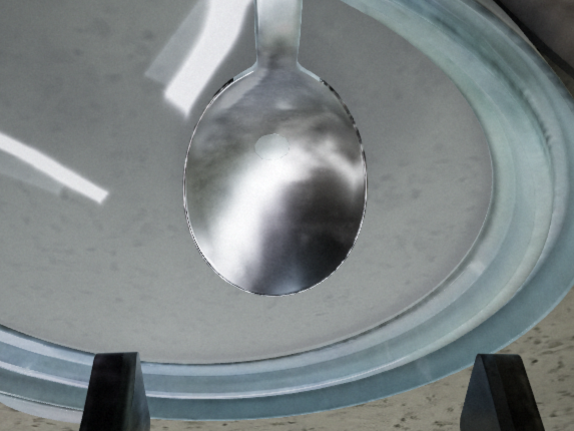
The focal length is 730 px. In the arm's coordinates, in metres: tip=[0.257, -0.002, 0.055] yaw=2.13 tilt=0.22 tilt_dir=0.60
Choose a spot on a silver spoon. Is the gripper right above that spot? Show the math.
Silver spoon: at (252, 232)
Going straight down, the gripper lands at: (294, 176)
Error right in the image: about -0.009 m
Error up in the image: about -0.014 m
Image right, in the arm's axes = (cos(yaw), sin(yaw)) = (cos(2.13), sin(2.13)) = (-0.531, 0.848)
Image up, in the arm's axes = (-sin(yaw), cos(yaw)) = (-0.848, -0.531)
Move = error right * image right + error up * image up = -0.009 * (-0.531, 0.848) + (-0.014) * (-0.848, -0.531) = (0.017, 0.000) m
Target = tip + move = (0.257, -0.002) + (0.017, 0.000) = (0.274, -0.002) m
Distance to move = sqrt(0.017^2 + 0.000^2) = 0.017 m
Lined up (within 0.02 m)? 0.017 < 0.02, so yes
